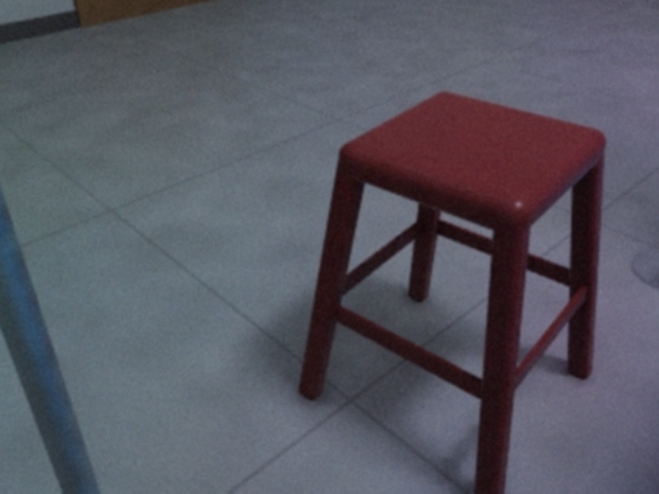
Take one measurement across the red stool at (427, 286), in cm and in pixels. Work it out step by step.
True size ~ 44.9 cm
Edges: (320, 268), (595, 315)
Size in pixels = sqrt((595 - 320)**2 + (315 - 268)**2) = 279 px
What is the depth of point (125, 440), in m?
1.00
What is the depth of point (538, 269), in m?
1.05
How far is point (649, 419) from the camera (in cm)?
101.4
